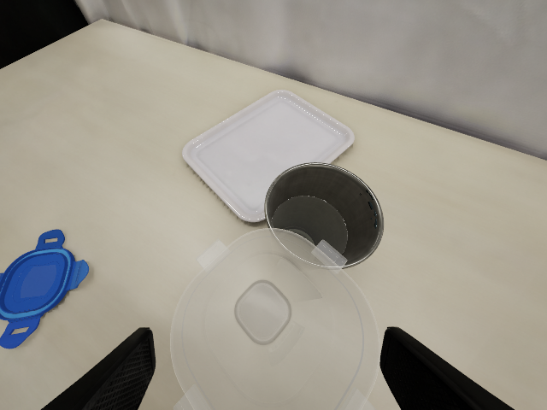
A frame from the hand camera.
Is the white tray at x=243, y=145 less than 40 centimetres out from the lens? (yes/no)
yes
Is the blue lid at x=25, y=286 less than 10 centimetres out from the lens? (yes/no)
no
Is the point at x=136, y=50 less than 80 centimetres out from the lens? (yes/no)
yes
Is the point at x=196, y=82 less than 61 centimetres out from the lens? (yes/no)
yes
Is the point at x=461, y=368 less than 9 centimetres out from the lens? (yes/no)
no
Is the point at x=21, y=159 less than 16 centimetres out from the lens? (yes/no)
no
